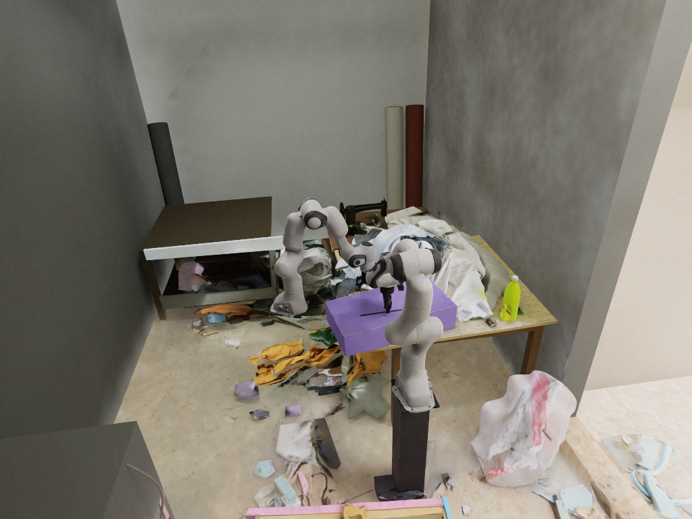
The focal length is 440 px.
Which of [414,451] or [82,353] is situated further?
[82,353]

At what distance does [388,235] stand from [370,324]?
0.725m

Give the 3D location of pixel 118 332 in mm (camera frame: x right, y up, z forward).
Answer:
(-1592, -513, 3096)

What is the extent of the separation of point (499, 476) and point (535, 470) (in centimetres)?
18.8

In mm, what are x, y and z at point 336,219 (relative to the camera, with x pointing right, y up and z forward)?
(-48, 210, 2346)

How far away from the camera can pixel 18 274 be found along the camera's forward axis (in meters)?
2.075

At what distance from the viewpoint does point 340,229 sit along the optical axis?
2.378 metres

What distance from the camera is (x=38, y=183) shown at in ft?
7.602

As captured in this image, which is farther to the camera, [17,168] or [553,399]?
[553,399]

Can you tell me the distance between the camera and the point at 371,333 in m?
2.264

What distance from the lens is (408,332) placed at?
1.837m

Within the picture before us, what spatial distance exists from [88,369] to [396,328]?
1939 mm

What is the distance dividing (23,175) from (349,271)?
1.839m

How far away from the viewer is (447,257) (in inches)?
110.72

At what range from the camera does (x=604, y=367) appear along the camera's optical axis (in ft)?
10.362

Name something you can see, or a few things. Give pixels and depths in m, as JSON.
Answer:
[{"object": "whitish flat scrap", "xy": [294, 438], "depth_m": 2.697}, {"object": "dark flat scrap", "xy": [322, 445], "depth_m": 2.627}, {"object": "orange cloth", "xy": [320, 356], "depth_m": 3.261}]

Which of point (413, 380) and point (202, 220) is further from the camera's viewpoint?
point (202, 220)

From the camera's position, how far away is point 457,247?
291.7 cm
